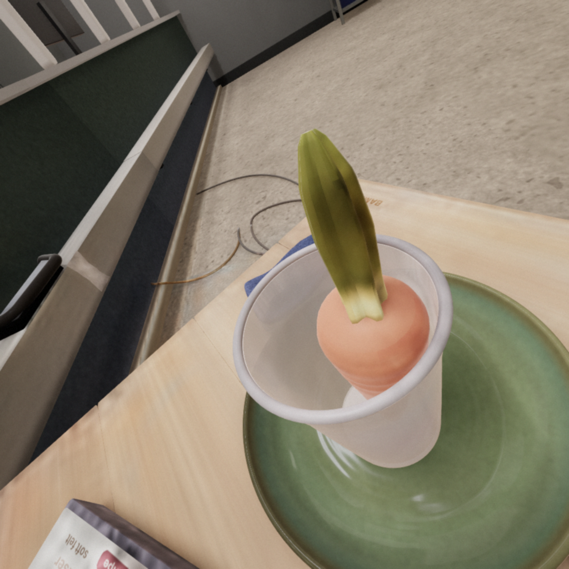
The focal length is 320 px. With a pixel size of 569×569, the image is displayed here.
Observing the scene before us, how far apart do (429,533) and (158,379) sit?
290 mm

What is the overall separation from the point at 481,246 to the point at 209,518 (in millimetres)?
315

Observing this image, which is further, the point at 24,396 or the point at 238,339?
the point at 24,396

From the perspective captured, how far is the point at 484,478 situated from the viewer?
6.89 inches

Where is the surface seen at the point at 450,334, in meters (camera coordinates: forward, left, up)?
(0.233, -0.121, -0.037)

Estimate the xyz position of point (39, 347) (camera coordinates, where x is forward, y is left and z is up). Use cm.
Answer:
(65.2, 50.2, -12.9)

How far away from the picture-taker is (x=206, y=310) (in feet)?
1.309

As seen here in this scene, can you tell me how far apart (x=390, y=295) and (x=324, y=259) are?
0.031 metres

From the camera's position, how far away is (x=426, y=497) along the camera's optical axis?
182mm

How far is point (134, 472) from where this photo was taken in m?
0.291

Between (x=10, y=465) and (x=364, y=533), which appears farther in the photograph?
(x=10, y=465)

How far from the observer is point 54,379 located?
25.90 inches

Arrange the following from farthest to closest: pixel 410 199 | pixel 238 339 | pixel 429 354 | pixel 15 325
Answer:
pixel 15 325, pixel 410 199, pixel 238 339, pixel 429 354

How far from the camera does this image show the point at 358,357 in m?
0.110

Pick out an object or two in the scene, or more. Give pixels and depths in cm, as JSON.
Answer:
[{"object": "orange carrot", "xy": [376, 340], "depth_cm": 10.8}]

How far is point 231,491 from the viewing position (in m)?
0.242

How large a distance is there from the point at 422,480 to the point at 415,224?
240 millimetres

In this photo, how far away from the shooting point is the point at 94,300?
0.823 m
